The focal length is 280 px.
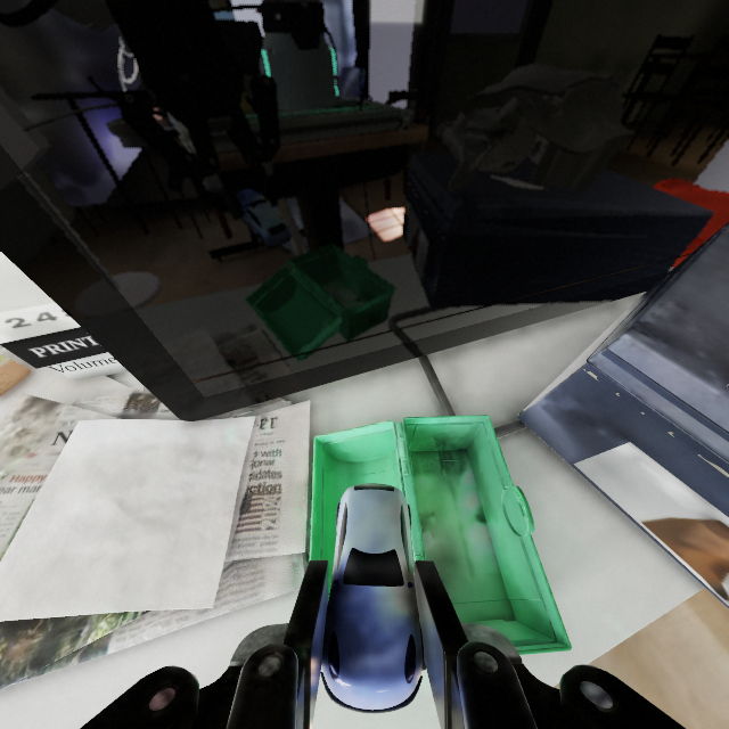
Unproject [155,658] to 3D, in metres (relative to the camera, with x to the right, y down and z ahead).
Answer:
(-0.139, 0.196, 0.185)

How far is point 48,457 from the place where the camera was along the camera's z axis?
0.237m

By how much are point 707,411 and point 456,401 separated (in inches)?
6.96

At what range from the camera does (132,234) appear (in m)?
0.133

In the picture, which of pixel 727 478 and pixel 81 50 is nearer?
pixel 81 50

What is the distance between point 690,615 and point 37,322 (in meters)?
1.308

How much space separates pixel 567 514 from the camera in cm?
24.4

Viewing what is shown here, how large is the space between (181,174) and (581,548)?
366 mm

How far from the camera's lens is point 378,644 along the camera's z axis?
3.25 inches

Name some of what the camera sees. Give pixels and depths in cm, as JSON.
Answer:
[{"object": "printed paper", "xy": [265, 580], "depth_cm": 20.4}, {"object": "white paper", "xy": [134, 553], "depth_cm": 19.3}, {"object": "dark box", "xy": [669, 465], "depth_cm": 19.1}]

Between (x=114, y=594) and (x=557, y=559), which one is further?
(x=557, y=559)

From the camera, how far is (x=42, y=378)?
31.1 centimetres

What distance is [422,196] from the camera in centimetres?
17.0

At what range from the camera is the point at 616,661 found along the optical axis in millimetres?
616

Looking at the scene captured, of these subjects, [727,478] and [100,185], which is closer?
[100,185]

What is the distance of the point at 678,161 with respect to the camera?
224 mm

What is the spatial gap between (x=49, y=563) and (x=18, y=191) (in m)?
0.229

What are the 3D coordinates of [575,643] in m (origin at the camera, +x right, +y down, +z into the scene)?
(0.148, 0.195, 0.195)
